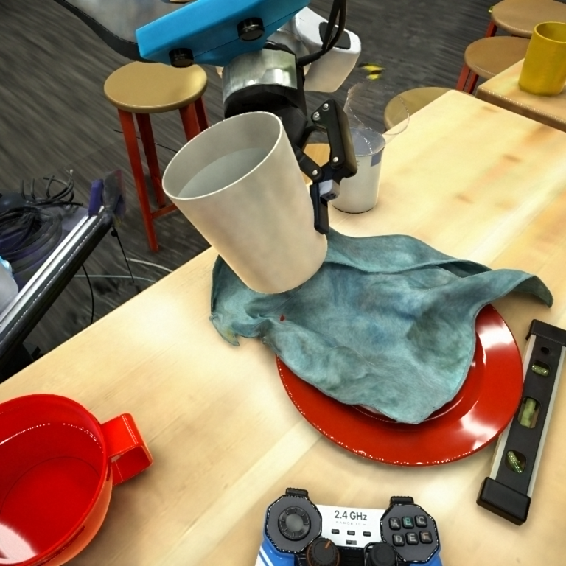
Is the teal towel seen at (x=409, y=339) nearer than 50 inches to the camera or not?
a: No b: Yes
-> b: Yes
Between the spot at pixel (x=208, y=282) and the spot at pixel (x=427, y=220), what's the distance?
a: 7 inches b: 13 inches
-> b: 13 inches
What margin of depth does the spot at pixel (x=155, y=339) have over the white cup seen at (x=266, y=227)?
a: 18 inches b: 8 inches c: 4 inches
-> b: 8 inches
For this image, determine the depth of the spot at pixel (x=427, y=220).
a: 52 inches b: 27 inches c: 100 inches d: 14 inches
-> b: 27 inches
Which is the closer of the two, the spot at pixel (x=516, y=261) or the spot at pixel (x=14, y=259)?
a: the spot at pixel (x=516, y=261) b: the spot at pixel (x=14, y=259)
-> a: the spot at pixel (x=516, y=261)
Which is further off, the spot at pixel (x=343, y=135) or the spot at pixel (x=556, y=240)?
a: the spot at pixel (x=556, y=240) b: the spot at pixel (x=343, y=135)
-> a: the spot at pixel (x=556, y=240)
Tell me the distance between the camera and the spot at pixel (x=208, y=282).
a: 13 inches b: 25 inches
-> b: 25 inches
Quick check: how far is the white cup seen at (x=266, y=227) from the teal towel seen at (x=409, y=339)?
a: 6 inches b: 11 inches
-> b: 11 inches
